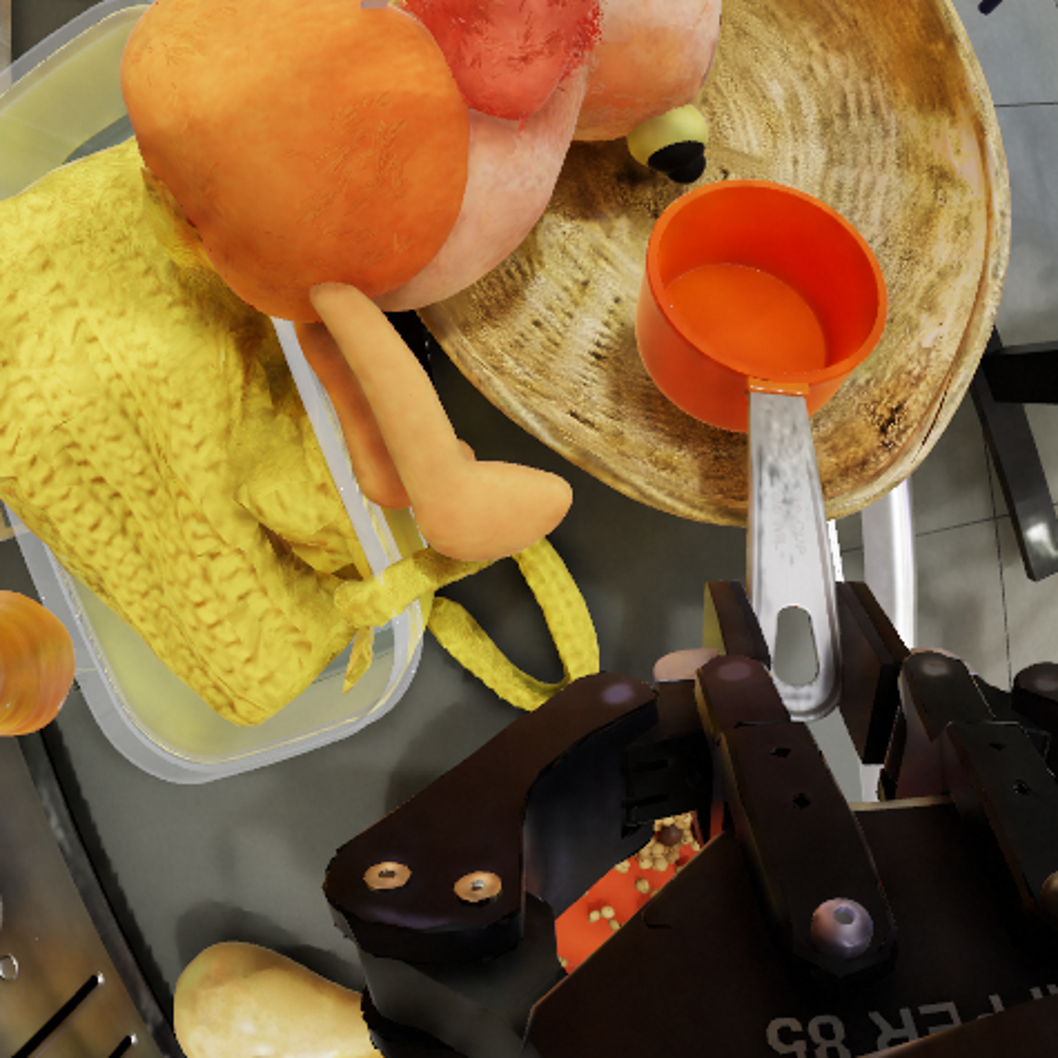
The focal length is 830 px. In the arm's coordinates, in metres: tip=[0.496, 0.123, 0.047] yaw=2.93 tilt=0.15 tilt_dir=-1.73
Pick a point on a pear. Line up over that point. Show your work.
Pear: at (295, 1023)
Spot straight below the gripper: (727, 537)
Error right in the image: about -0.160 m
Error up in the image: about -0.182 m
Image right, in the arm's axes = (cos(yaw), sin(yaw)) = (cos(2.93), sin(2.93)) = (-0.978, 0.210)
Image up, in the arm's axes = (-sin(yaw), cos(yaw)) = (-0.210, -0.978)
Move = error right * image right + error up * image up = -0.160 * (-0.978, 0.210) + (-0.182) * (-0.210, -0.978) = (0.195, 0.144) m
Target = tip + move = (0.496, 0.123) + (0.195, 0.144) = (0.691, 0.267) m
Distance to move = sqrt(0.195^2 + 0.144^2) = 0.242 m
Lined up to begin with (within 0.02 m)? 0.242 >= 0.02, so no
